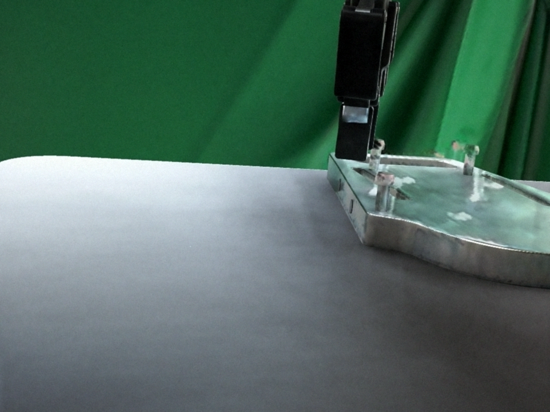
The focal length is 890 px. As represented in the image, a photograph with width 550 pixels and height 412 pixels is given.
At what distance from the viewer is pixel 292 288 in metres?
0.452

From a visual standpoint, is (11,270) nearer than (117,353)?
No

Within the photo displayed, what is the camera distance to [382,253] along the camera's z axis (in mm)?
531

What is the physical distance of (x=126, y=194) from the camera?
610 mm

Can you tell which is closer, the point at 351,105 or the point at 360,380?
the point at 360,380

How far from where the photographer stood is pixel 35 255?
46.2cm

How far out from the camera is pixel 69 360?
34.1 cm

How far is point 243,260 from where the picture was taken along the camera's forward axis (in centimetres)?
48.9

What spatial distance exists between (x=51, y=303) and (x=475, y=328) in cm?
19.7

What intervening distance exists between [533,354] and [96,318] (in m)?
0.194

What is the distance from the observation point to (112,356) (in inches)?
13.74

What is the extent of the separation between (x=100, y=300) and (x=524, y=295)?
0.742 ft

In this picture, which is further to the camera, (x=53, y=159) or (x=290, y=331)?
(x=53, y=159)

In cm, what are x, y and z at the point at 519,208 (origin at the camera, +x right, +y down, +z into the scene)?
(16.3, 0.2, 59.4)

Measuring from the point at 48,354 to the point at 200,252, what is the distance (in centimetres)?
16.1

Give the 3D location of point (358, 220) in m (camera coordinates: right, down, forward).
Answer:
(0.053, 0.009, 0.565)

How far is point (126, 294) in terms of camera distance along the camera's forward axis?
1.374 feet
